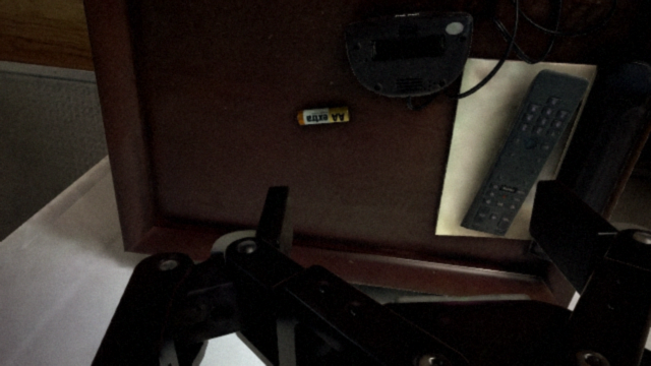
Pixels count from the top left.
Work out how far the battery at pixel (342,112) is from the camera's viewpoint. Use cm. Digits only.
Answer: 43.2
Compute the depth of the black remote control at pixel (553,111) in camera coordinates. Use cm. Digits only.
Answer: 39.1
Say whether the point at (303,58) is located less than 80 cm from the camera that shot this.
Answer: Yes
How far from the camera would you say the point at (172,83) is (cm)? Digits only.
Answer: 44.9
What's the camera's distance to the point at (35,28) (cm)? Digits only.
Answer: 111.6
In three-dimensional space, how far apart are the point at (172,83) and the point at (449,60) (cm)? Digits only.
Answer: 26.5
